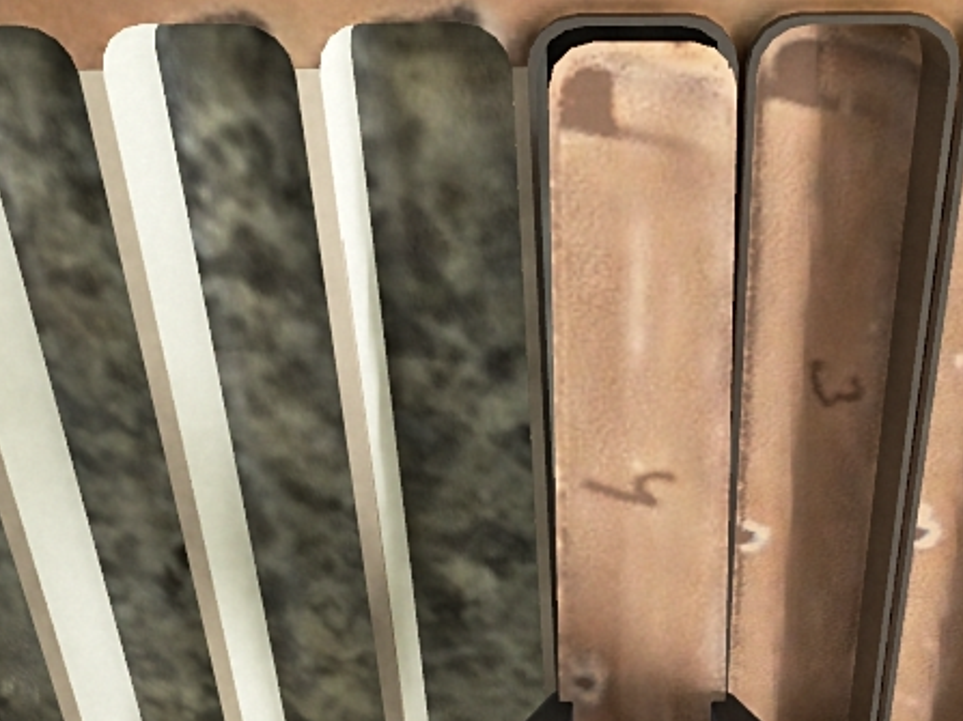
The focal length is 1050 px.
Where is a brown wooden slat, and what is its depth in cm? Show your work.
Location: (621, 412)
Edge pixels: (553, 416), (729, 416)
Size in the image = 729 - 553 = 176 px
Real size ≈ 2.1 cm
Distance = focal length · real size / size in the image = 1050 · 2.1 / 176 = 12.5 cm
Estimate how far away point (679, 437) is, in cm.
12.3
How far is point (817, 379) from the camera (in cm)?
14.2
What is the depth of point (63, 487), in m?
0.152
